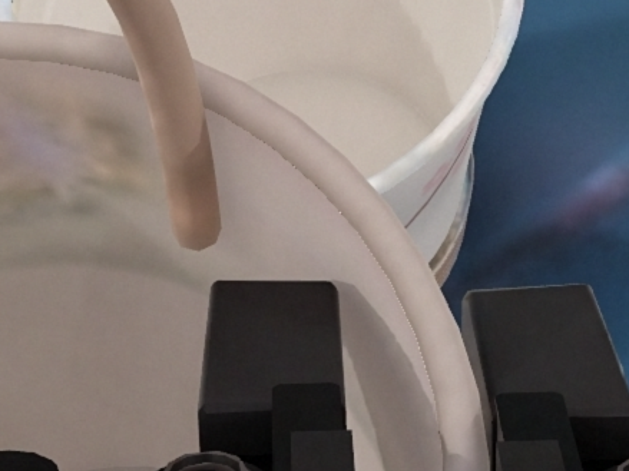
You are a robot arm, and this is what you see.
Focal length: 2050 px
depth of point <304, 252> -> 136 mm
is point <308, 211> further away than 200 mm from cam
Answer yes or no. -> No
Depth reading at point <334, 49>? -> 335 mm
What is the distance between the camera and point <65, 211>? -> 149 mm
